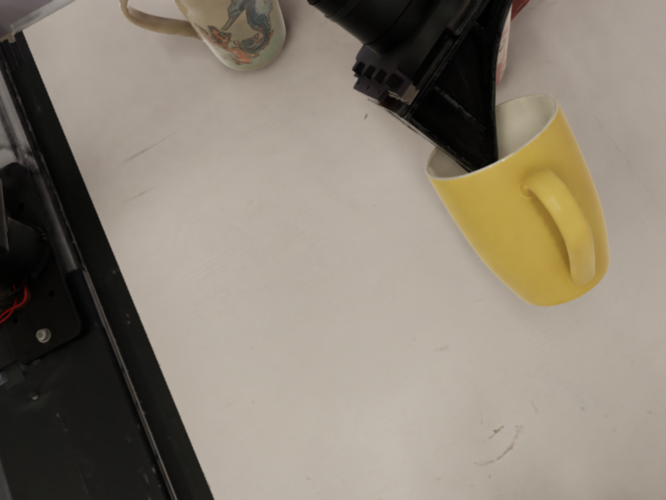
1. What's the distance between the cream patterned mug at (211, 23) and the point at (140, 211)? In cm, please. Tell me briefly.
Straight line: 19.0 cm.
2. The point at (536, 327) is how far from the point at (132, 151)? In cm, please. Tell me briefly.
It comes to 41.9 cm.
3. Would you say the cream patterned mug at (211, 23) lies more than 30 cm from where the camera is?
yes
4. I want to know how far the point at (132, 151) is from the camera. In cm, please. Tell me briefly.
Around 69.0 cm.
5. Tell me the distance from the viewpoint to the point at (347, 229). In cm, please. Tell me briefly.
The camera is 62.6 cm from the point at (347, 229).
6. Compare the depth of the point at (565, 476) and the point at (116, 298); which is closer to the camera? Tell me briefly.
The point at (565, 476).
